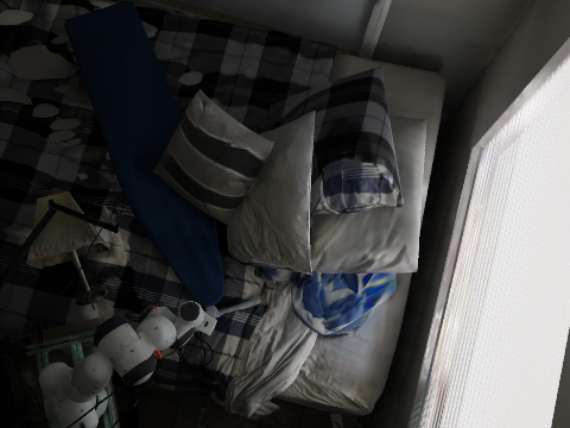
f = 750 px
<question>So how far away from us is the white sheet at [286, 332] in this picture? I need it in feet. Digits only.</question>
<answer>10</answer>
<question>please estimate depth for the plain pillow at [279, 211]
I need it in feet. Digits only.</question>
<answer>9</answer>
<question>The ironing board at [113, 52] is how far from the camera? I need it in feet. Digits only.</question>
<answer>10</answer>
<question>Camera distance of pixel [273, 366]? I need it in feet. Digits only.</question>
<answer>10</answer>
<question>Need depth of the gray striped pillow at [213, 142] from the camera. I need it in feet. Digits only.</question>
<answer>9</answer>
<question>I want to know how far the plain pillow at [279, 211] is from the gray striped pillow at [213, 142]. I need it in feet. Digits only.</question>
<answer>1</answer>
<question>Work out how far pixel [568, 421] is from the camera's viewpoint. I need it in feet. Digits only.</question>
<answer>5</answer>
